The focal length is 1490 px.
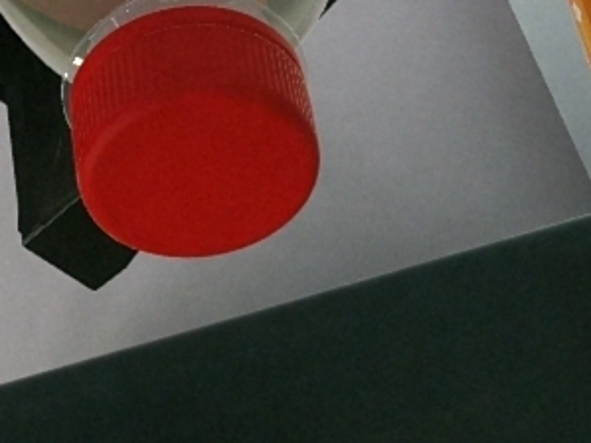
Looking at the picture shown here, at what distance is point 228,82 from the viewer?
174 mm

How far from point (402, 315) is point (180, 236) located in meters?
0.416

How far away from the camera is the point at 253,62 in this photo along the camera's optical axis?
0.587ft

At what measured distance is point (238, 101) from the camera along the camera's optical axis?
0.175 m

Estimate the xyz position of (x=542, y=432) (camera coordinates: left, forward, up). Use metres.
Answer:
(-0.097, 0.590, -0.083)

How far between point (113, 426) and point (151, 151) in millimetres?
414

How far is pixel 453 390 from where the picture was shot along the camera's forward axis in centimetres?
59.2

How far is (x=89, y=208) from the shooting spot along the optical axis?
0.184 m

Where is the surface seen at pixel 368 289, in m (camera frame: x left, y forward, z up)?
(-0.030, 0.607, -0.028)

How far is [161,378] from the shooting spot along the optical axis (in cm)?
58.6

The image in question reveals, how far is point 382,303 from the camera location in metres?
0.602

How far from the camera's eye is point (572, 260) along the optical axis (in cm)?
61.2

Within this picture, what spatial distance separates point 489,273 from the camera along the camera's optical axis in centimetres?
60.8

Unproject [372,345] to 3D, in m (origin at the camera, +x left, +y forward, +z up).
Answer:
(-0.031, 0.596, -0.049)
